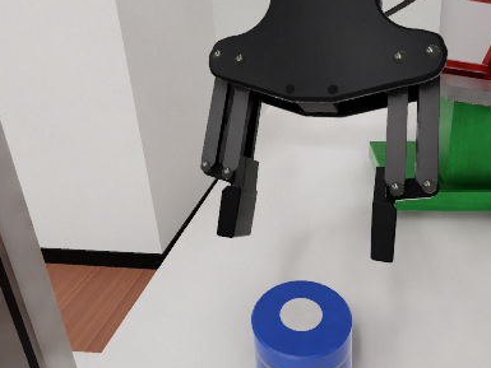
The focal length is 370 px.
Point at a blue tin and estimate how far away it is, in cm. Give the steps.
Location: (316, 332)
Edges: (253, 347), (351, 347)
Apparent size = 351 - 253 = 98 px
Real size ≈ 3.5 cm
Distance = focal length · real size / apparent size = 370 · 3.5 / 98 = 13.2 cm
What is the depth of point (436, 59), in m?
0.12
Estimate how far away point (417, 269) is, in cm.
19.8
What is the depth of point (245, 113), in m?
0.15
